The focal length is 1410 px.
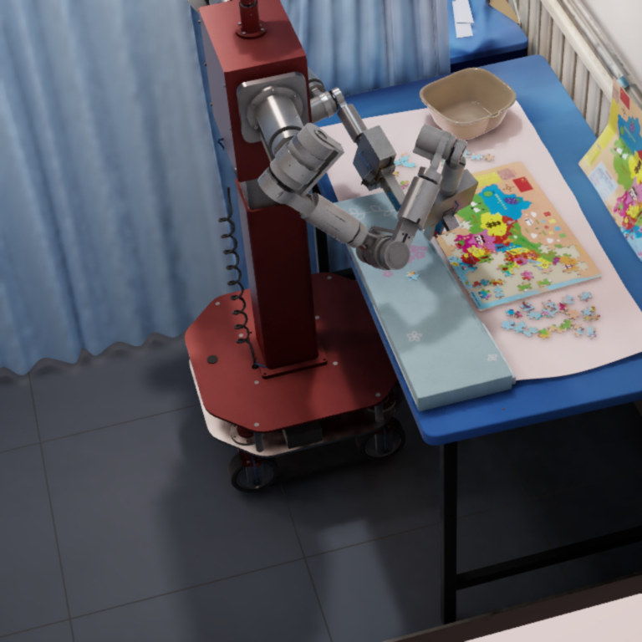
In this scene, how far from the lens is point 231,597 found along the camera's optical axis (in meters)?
3.494

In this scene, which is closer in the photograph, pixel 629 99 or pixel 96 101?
pixel 629 99

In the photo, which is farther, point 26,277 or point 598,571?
point 26,277

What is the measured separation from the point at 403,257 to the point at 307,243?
46.5 centimetres

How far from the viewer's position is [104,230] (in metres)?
3.804

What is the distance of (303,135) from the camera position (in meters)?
2.736

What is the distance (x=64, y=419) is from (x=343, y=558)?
932 mm

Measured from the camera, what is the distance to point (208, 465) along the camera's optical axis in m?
3.803

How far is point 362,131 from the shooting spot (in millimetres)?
3239

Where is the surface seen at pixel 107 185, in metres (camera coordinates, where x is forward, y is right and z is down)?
(3.714, -0.563, -0.356)

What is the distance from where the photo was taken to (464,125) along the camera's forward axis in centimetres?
347.0

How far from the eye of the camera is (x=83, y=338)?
4.097m

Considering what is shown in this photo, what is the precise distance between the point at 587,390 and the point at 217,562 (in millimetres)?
1144

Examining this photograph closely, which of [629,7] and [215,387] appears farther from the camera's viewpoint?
[215,387]

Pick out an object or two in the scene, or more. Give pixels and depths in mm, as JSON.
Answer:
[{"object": "beige plastic basin", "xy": [463, 105], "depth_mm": 3639}, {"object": "pale blue rectangular slab", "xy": [461, 358], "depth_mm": 2948}, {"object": "white papers", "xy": [462, 20], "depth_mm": 3916}, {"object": "pink mat", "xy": [551, 351], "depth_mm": 3002}, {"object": "map puzzle board", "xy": [520, 226], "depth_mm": 3287}]

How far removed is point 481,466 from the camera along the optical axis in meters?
3.742

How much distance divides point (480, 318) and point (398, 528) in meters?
0.767

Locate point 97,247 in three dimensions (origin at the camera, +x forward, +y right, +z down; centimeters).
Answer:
(387.3, -61.4, -20.1)
